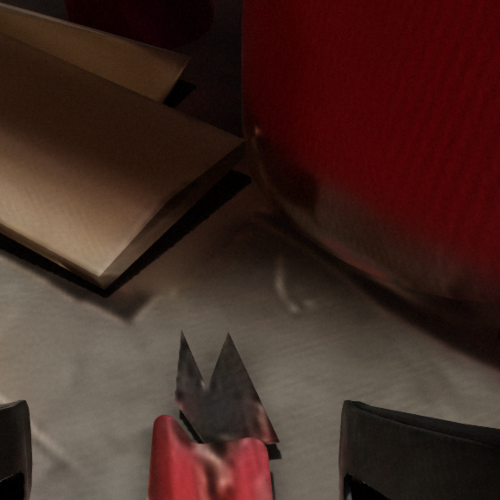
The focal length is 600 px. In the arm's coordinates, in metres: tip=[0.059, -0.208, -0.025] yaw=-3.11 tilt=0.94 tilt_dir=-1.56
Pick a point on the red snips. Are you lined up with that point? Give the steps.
Red snips: pixel (236, 466)
Going straight down, the gripper lands: below the image
Error right in the image: about 0.015 m
Error up in the image: about 0.018 m
Image right, in the arm's axes = (cos(yaw), sin(yaw)) = (cos(-3.11), sin(-3.11)) = (-1.000, -0.032)
Image up, in the arm's axes = (-sin(yaw), cos(yaw)) = (0.032, -1.000)
Move = error right * image right + error up * image up = 0.015 * (-1.000, -0.032) + 0.018 * (0.032, -1.000) = (-0.014, -0.018) m
Target = tip + move = (0.059, -0.208) + (-0.014, -0.018) = (0.045, -0.226) m
Length of the move = sqrt((-0.014)^2 + (-0.018)^2) = 0.023 m
Lined up (within 0.02 m)? 0.023 >= 0.02, so no
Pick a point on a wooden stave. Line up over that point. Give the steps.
Wooden stave: pixel (67, 136)
Going straight down, the gripper lands: below the image
Error right in the image: about -0.041 m
Error up in the image: about 0.131 m
Image right, in the arm's axes = (cos(yaw), sin(yaw)) = (cos(-3.11), sin(-3.11)) = (-1.000, -0.032)
Image up, in the arm's axes = (-sin(yaw), cos(yaw)) = (0.032, -1.000)
Move = error right * image right + error up * image up = -0.041 * (-1.000, -0.032) + 0.131 * (0.032, -1.000) = (0.045, -0.130) m
Target = tip + move = (0.059, -0.208) + (0.045, -0.130) = (0.104, -0.338) m
Length of the move = sqrt(0.045^2 + (-0.130)^2) = 0.138 m
Lined up to begin with (within 0.02 m)? 0.138 >= 0.02, so no
